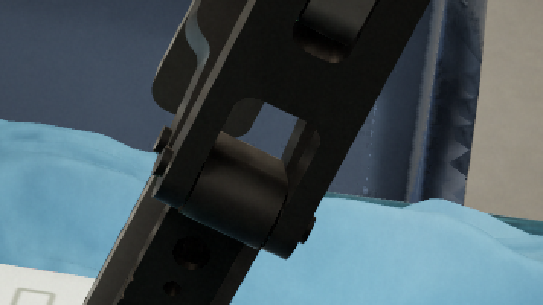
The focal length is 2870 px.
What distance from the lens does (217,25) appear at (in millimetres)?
480

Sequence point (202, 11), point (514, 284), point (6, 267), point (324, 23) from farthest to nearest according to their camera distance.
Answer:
1. point (514, 284)
2. point (6, 267)
3. point (202, 11)
4. point (324, 23)

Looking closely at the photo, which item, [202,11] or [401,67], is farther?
[401,67]

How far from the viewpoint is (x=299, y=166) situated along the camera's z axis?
1.523 feet

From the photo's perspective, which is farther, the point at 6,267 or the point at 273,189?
the point at 6,267

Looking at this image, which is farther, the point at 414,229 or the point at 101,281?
the point at 414,229

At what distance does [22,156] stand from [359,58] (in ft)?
1.411

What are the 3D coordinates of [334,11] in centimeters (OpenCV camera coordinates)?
(1.0, -2.2, 44.5)

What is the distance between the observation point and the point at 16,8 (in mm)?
1083

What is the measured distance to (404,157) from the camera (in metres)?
1.109

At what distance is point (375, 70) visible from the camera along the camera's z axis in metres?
0.449

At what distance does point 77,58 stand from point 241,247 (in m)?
0.614

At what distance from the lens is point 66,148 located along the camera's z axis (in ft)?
2.877

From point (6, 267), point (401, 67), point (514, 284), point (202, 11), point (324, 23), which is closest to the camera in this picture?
point (324, 23)

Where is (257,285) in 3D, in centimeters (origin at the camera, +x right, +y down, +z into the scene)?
(-0.4, 3.9, 84.8)

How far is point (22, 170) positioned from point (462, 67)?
1.154ft

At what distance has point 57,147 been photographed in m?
0.877

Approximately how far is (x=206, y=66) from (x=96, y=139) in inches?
16.14

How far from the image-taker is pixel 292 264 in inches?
33.51

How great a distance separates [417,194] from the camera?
1143 mm

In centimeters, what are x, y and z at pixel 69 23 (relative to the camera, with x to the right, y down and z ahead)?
(-7.6, -4.9, 108.4)

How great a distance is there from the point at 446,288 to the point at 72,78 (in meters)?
0.291

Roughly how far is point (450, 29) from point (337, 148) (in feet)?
2.388
